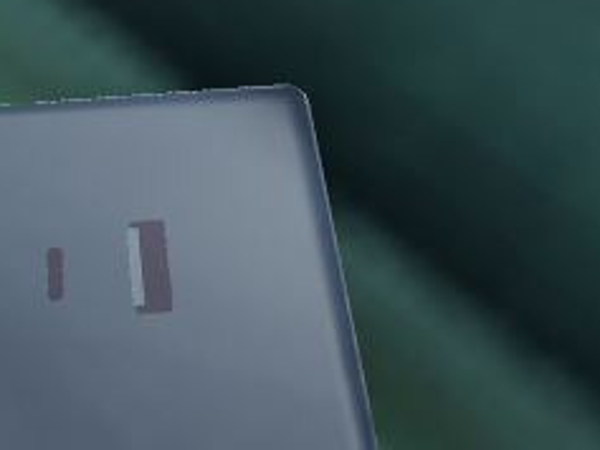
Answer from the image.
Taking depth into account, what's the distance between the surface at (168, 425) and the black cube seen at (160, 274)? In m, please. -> approx 0.019 m
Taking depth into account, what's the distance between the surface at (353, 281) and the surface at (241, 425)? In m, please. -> approx 0.076 m
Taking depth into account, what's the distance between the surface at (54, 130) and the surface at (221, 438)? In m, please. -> approx 0.046 m
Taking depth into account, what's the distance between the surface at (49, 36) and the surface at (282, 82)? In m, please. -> approx 0.052 m
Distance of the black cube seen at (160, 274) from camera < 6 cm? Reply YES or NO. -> NO
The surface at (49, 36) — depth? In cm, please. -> About 20.1 cm.
